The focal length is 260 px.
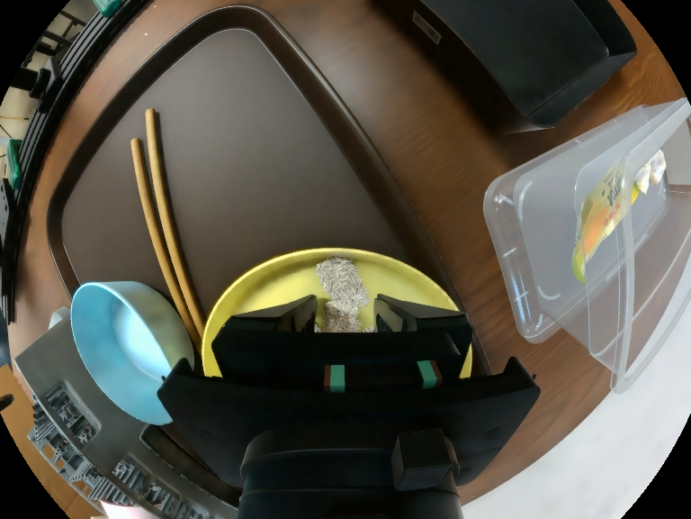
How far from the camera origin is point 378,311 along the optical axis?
13.4 cm

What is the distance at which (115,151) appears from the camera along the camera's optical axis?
5.52 inches

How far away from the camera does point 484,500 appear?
0.753 ft

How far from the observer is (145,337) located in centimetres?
17.0

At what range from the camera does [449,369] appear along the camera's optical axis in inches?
2.57

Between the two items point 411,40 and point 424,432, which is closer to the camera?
point 424,432

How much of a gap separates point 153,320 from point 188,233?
63 mm

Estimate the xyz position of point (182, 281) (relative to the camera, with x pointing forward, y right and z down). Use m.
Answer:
(0.154, -0.112, 0.015)

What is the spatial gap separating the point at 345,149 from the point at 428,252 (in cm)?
7.7

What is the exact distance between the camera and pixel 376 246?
6.19 inches

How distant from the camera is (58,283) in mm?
169

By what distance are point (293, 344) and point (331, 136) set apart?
123 millimetres

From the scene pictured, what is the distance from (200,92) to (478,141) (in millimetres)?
194

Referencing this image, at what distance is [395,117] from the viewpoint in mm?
145

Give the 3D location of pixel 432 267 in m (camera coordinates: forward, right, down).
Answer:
(0.147, 0.051, 0.004)

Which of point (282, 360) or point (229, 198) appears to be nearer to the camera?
point (282, 360)

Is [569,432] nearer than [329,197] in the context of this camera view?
No
